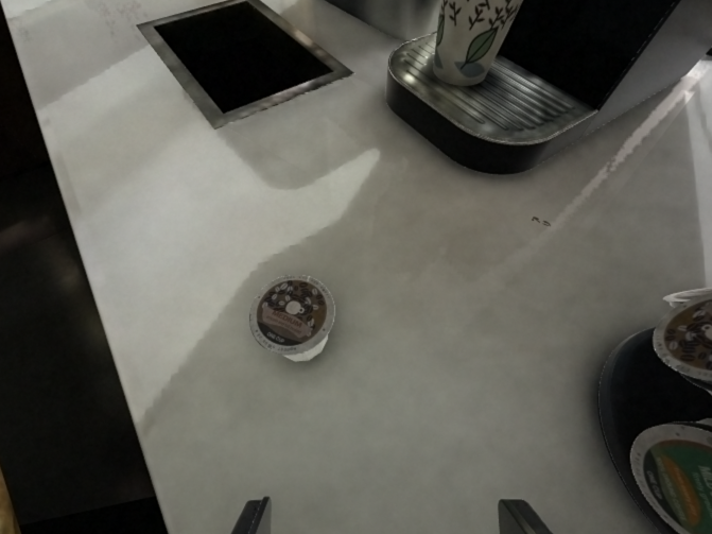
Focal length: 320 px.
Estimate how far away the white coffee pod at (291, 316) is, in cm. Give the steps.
Real size ≈ 5.0 cm
Edges: (277, 354), (307, 276)
Apparent size = √((307 - 277)² + (354 - 276)²) = 84 px
Depth = focal length · real size / apparent size = 320 · 5.0 / 84 = 19.0 cm
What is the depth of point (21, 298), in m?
1.182
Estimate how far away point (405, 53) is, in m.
0.349
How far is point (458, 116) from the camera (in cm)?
29.2
